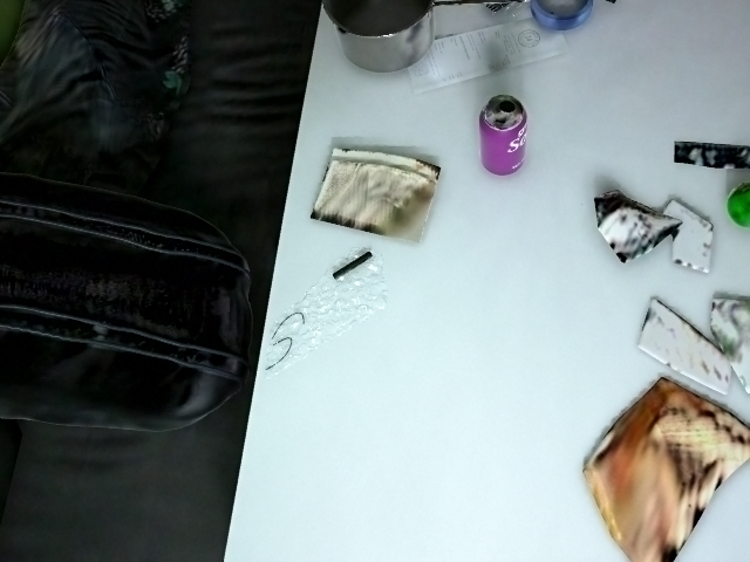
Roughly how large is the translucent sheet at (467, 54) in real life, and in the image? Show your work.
Real size ≈ 23.9 cm
Edges: (409, 71), (558, 30)
Apparent size = √((558 − 409)² + (71 − 30)²) = 155 px
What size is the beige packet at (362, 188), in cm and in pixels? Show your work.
Real size ≈ 16.4 cm
Edges: (323, 179), (430, 204)
Apparent size = √((430 − 323)² + (204 − 179)²) = 110 px
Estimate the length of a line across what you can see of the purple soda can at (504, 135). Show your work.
Real size ≈ 6.5 cm
Edges: (479, 135), (527, 135)
Apparent size = 527 − 479 = 48 px
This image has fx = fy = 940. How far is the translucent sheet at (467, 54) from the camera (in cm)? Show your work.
Depth = focal length × real size ÷ apparent size = 940 × 23.9 ÷ 155 = 144.9 cm
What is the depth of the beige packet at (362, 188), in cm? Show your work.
Depth = focal length × real size ÷ apparent size = 940 × 16.4 ÷ 110 = 140.1 cm
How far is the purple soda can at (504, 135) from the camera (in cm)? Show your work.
Depth = focal length × real size ÷ apparent size = 940 × 6.5 ÷ 48 = 127.3 cm
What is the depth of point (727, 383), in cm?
119.6
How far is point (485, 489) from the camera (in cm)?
118.3
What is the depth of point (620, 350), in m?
1.234
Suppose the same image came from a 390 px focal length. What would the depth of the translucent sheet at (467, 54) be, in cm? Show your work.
Depth = focal length × real size ÷ apparent size = 390 × 23.9 ÷ 155 = 60.1 cm
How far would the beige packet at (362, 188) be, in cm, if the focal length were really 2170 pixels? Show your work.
Depth = focal length × real size ÷ apparent size = 2170 × 16.4 ÷ 110 = 323.5 cm
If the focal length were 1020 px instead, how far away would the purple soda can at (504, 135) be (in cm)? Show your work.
Depth = focal length × real size ÷ apparent size = 1020 × 6.5 ÷ 48 = 138.1 cm
